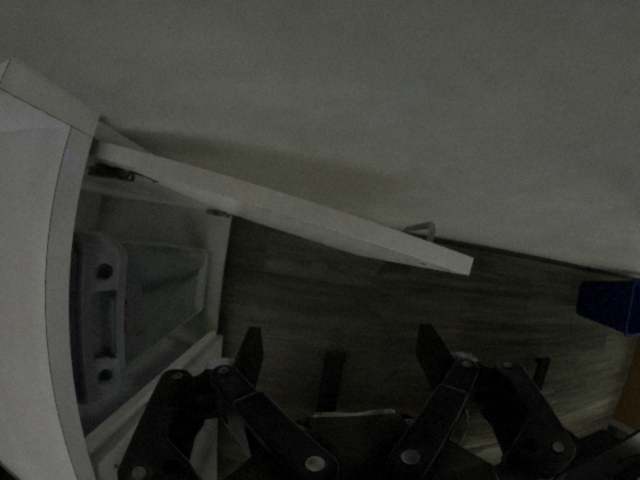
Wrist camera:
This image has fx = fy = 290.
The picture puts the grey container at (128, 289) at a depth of 441 millimeters.
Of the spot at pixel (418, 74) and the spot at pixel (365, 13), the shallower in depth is the spot at pixel (365, 13).
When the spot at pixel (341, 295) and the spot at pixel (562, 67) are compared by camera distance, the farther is the spot at pixel (341, 295).
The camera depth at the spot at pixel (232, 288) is 1061 millimeters.
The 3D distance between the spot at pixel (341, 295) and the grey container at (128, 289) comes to 772 millimeters.
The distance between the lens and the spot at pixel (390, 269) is 1084 millimeters.
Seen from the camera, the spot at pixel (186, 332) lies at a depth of 924 millimeters.
